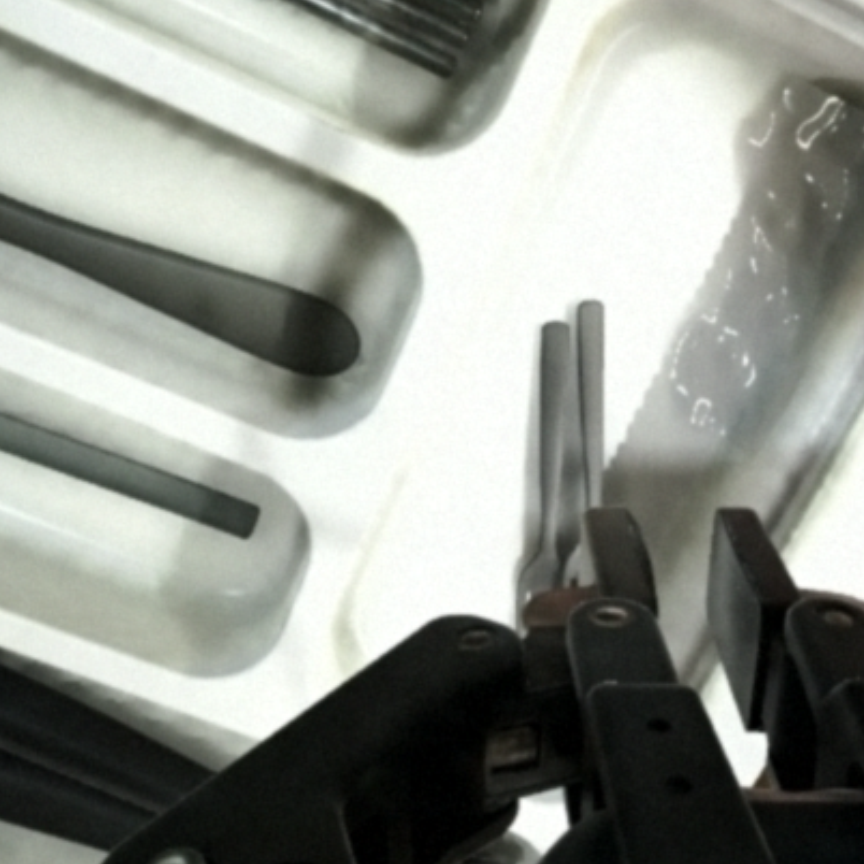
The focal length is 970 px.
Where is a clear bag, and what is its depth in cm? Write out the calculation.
Location: (817, 142)
Edge pixels: (685, 420), (859, 108)
Size in the image = sqrt((859 - 685)^2 + (420 - 108)^2) = 357 px
Actual size: about 8.2 cm
Distance from the camera = focal length * actual size / size in the image = 970 * 8.2 / 357 = 22.3 cm
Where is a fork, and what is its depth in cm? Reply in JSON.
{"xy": [592, 372], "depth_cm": 24.1}
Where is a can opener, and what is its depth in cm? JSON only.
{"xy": [65, 751], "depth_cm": 24.9}
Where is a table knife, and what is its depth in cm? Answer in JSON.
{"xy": [250, 306], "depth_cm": 23.3}
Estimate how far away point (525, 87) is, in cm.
19.3
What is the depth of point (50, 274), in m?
0.233
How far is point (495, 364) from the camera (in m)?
0.244
